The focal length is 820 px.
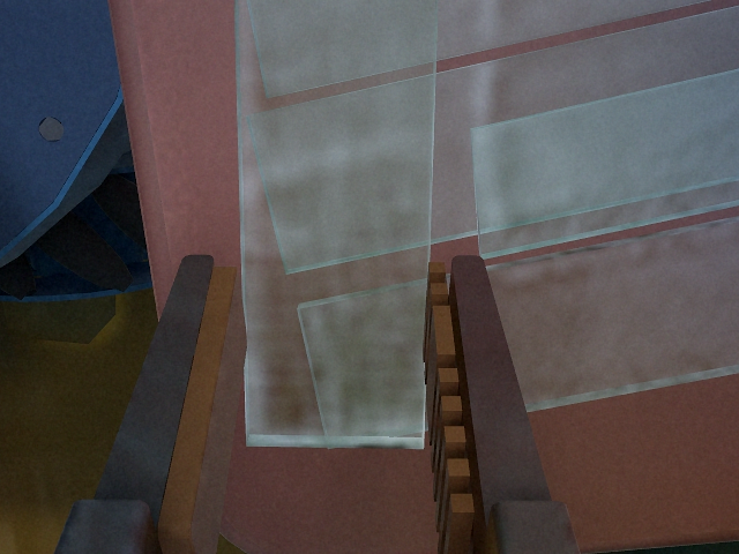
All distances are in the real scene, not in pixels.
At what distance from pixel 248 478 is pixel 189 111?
0.077 meters

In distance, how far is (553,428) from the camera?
171mm

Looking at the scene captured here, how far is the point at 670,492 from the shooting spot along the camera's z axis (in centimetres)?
17.5

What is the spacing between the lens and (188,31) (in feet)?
0.492

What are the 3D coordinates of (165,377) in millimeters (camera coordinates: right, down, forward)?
(-22, 11, 88)

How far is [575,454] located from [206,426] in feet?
0.357

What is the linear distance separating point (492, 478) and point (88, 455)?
29.26 inches

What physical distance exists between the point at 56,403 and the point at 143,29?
659 mm

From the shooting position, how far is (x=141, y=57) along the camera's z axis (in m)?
0.151

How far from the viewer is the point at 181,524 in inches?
2.97

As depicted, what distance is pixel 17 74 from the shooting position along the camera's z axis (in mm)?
407

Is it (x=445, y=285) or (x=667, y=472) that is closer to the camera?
(x=445, y=285)

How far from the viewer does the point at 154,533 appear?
74 mm

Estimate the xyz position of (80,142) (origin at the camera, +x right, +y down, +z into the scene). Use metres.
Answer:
(-0.147, -0.068, 0.416)

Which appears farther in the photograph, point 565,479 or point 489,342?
point 565,479

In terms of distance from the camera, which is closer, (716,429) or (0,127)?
(716,429)

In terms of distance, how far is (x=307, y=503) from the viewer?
17.6 cm
